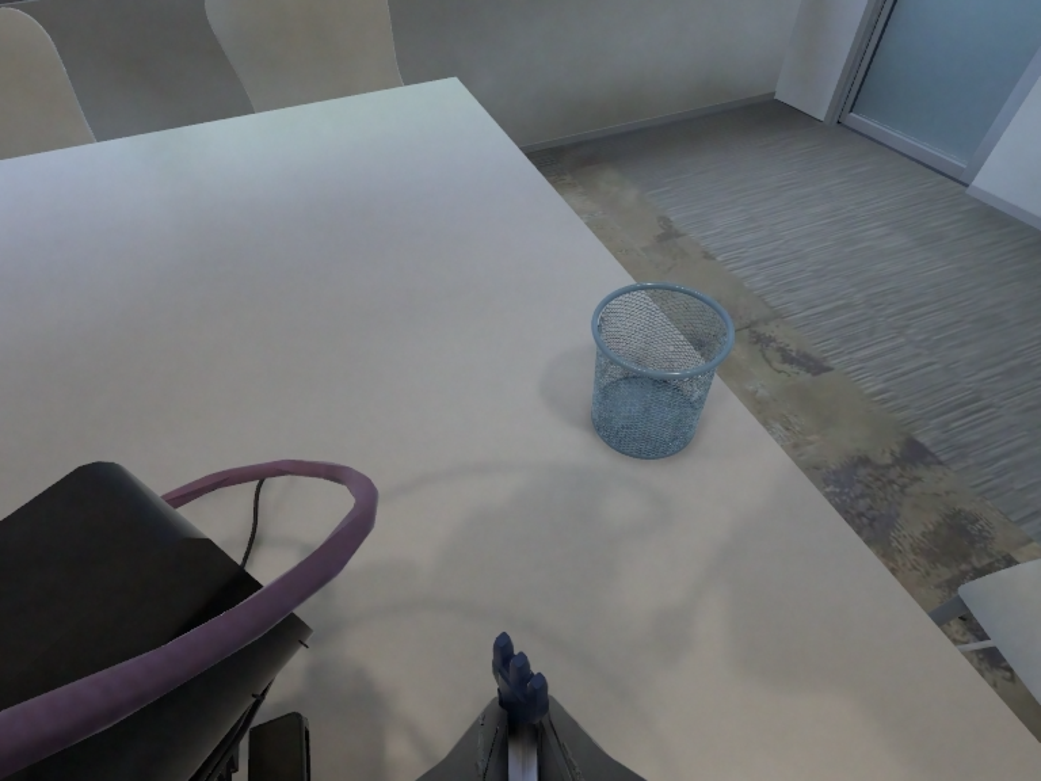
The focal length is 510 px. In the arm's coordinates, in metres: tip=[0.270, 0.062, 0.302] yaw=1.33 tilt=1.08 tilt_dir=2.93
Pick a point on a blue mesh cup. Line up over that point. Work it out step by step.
Blue mesh cup: pixel (625, 416)
Going straight down, the gripper lands at: (544, 779)
Offset right in the picture ≈ 0.070 m
Offset up in the picture ≈ 0.224 m
Picture right, in the arm's axes = (cos(yaw), sin(yaw)) = (cos(1.33), sin(1.33)) = (0.238, 0.971)
Picture up, in the arm's axes = (-sin(yaw), cos(yaw)) = (-0.971, 0.238)
Move = offset right · picture right + offset up · picture up = 0.070 · (0.238, 0.971) + 0.224 · (-0.971, 0.238) = (-0.201, 0.121) m
Goal = tip + move = (0.270, 0.062) + (-0.201, 0.121) = (0.069, 0.183) m
Length of the move = √((-0.201)² + 0.121²) = 0.235 m
Lined up before the move (within 0.02 m)? 0.235 ≥ 0.02, so no
